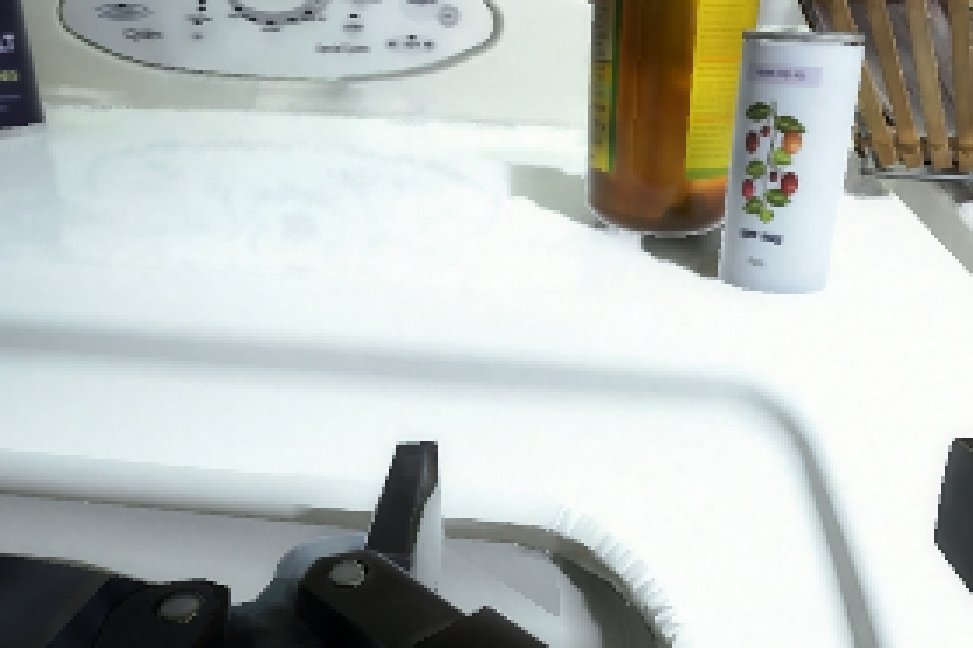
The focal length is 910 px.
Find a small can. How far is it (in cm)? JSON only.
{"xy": [785, 246], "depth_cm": 31.9}
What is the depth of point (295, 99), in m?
0.710
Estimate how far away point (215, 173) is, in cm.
50.2
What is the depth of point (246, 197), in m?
0.450
